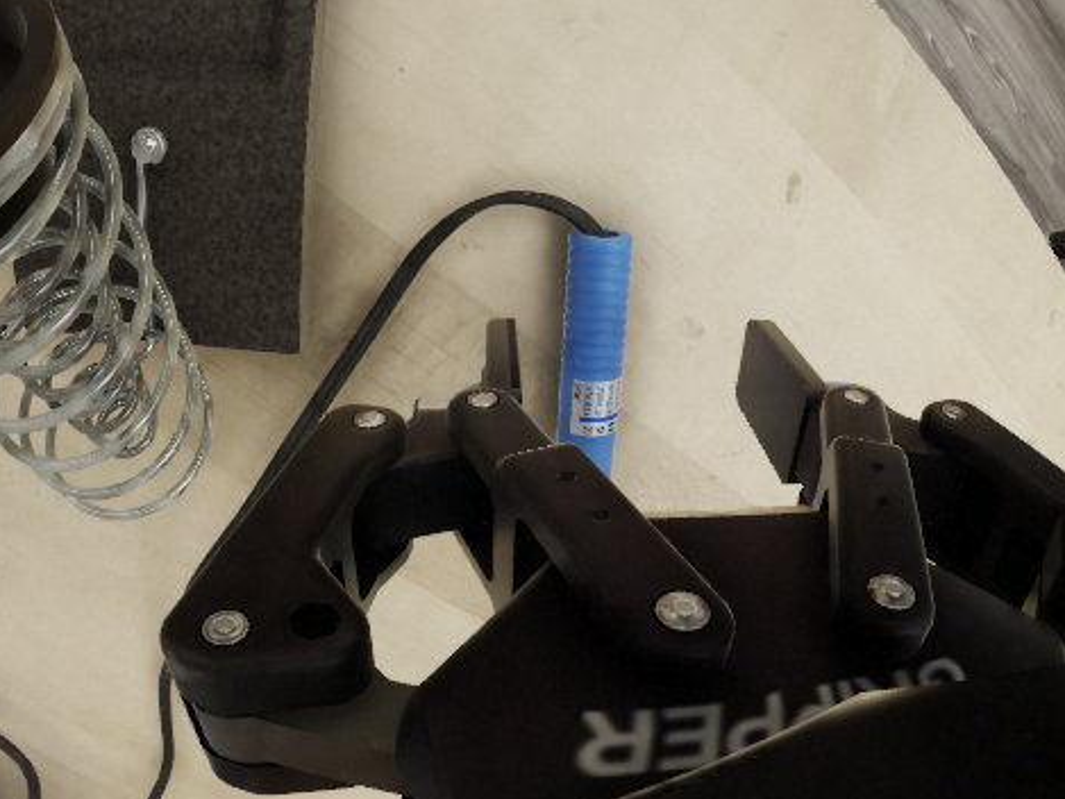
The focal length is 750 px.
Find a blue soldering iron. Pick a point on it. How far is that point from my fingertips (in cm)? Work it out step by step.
Where the fingertips would meet: at (627, 351), depth ≈ 17.2 cm
Blue soldering iron: at (584, 425), depth ≈ 19.6 cm
Ahead = object depth - fingertip depth = 19.6 - 17.2 = 2.4 cm
Right of the fingertips ≈ -0.7 cm
Down from the fingertips ≈ 2.0 cm
Distance = √(ahead² + right² + down²) = √(2.4² + (-0.7)² + 2.0²) = 3.2 cm
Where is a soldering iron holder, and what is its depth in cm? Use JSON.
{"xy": [46, 139], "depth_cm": 7.4}
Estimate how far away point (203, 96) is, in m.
0.16
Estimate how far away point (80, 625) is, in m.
0.25
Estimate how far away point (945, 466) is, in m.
0.12
